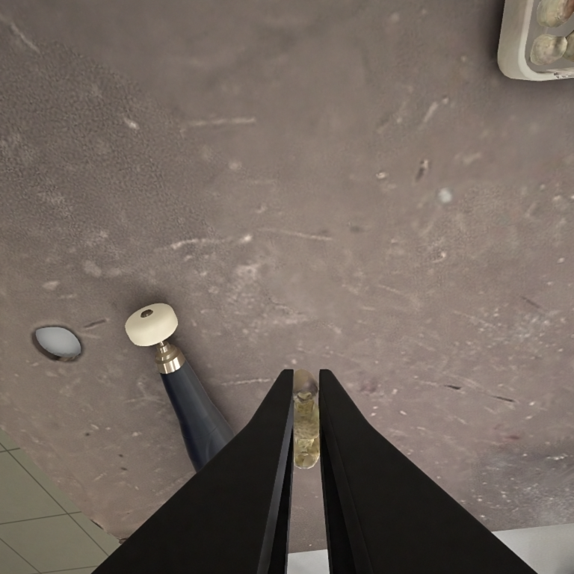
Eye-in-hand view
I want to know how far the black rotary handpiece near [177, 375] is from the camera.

Around 6.9 inches.

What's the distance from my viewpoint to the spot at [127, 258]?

It's roughly 6.4 inches from the lens.

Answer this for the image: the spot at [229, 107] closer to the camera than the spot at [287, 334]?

yes

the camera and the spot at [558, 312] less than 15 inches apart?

yes

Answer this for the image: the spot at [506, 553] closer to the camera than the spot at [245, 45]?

yes

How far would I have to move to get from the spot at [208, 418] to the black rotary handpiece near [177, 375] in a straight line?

About 1.1 inches apart.

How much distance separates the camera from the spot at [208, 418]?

Its depth is about 7.3 inches.

